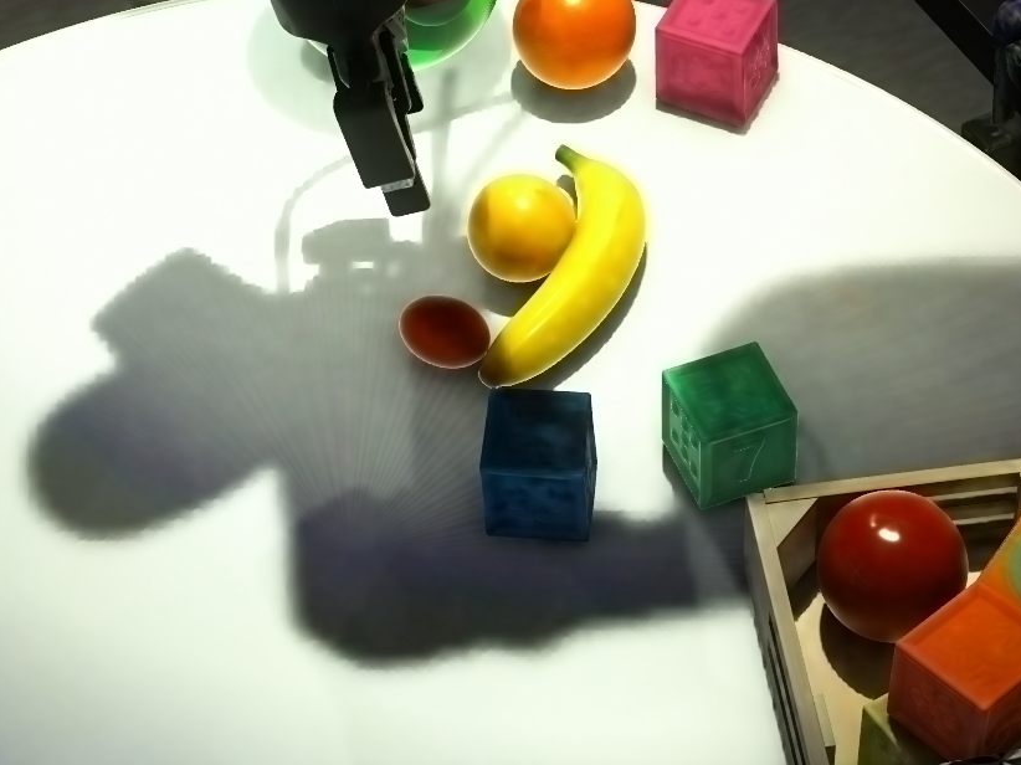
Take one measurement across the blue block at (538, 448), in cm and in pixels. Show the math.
True size: about 7.7 cm
Edges: (534, 538), (542, 389)
Size in the image = sqrt((542 - 534)^2 + (538 - 389)^2) = 149 px
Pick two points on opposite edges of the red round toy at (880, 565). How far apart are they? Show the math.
True size: about 7.2 cm
Edges: (828, 606), (946, 515)
Size in the image = sqrt((946 - 828)^2 + (606 - 515)^2) = 149 px
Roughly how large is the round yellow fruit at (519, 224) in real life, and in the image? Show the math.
True size: about 5.9 cm
Edges: (494, 275), (543, 178)
Size in the image = sqrt((543 - 494)^2 + (275 - 178)^2) = 109 px
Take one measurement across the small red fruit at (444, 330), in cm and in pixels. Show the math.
True size: about 3.8 cm
Edges: (433, 365), (455, 298)
Size in the image = sqrt((455 - 433)^2 + (365 - 298)^2) = 71 px
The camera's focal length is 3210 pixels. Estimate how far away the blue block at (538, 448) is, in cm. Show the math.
Distance = focal length * true size / size in the image = 3210 * 7.7 / 149 = 165.9 cm
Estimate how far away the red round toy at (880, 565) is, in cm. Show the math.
Distance = focal length * true size / size in the image = 3210 * 7.2 / 149 = 155.1 cm
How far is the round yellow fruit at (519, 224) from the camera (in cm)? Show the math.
Distance = focal length * true size / size in the image = 3210 * 5.9 / 109 = 173.8 cm
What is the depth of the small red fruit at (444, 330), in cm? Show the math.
Distance = focal length * true size / size in the image = 3210 * 3.8 / 71 = 171.8 cm
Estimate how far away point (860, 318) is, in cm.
174.8
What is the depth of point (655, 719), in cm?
157.0
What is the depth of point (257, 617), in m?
1.627
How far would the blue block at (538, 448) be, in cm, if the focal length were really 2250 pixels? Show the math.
Distance = focal length * true size / size in the image = 2250 * 7.7 / 149 = 116.3 cm
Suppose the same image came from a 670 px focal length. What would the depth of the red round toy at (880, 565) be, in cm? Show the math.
Distance = focal length * true size / size in the image = 670 * 7.2 / 149 = 32.4 cm
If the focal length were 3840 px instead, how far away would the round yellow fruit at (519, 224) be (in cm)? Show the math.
Distance = focal length * true size / size in the image = 3840 * 5.9 / 109 = 207.9 cm
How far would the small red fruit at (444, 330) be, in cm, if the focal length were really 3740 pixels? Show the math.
Distance = focal length * true size / size in the image = 3740 * 3.8 / 71 = 200.2 cm
